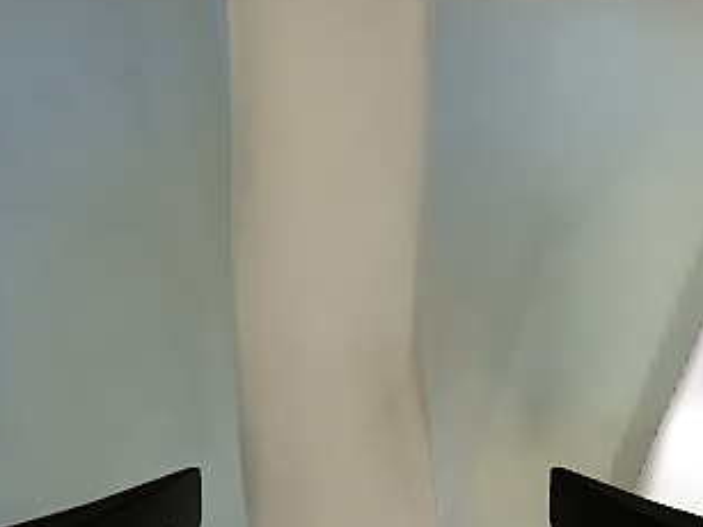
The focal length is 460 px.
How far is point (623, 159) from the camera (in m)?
0.122
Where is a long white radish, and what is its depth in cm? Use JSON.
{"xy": [356, 1], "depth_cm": 7.3}
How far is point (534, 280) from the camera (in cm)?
12.3
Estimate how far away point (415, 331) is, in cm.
9.4
